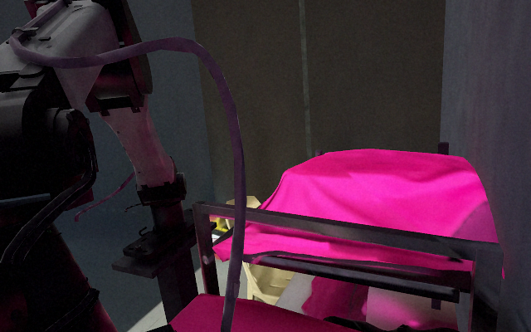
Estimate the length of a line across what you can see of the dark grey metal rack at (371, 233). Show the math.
Real span ≈ 30.1 cm
Edges: (280, 181), (502, 250)
Span in pixels = √((502 - 280)² + (250 - 181)²) = 232 px
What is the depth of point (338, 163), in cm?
55.9
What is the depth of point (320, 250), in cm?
42.0
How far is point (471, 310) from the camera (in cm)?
32.8
